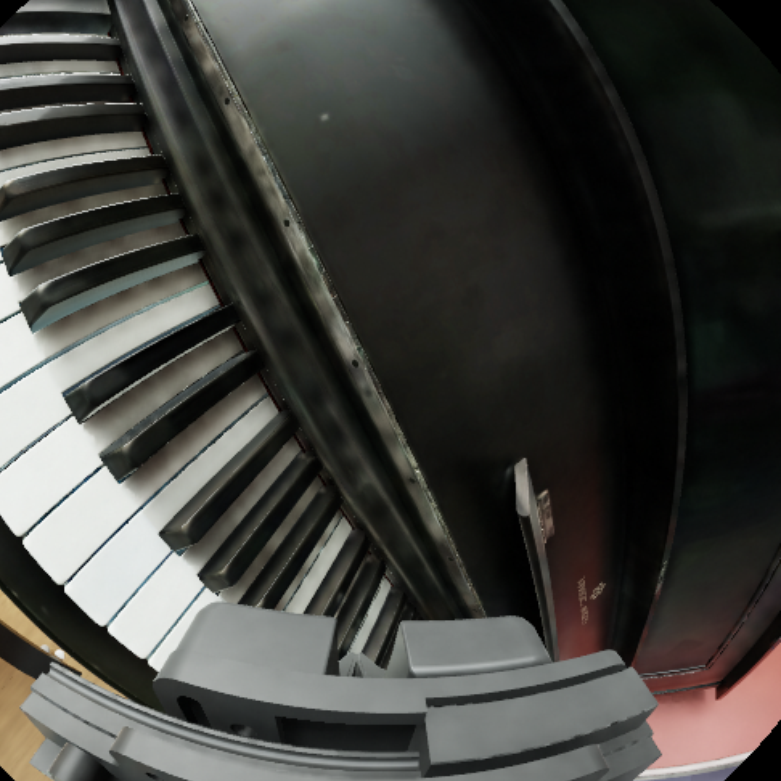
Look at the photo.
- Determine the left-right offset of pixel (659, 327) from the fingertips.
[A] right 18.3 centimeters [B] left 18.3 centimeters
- [A]
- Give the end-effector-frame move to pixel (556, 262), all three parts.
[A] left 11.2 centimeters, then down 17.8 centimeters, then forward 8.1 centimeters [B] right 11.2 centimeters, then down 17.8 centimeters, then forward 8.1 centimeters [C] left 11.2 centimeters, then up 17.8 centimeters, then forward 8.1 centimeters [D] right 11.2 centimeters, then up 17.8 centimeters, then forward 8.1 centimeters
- [D]
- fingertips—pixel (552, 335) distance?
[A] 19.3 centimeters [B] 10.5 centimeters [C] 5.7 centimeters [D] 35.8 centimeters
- [A]
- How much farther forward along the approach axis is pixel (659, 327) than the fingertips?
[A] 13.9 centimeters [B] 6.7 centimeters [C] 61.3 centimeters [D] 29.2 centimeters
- [B]
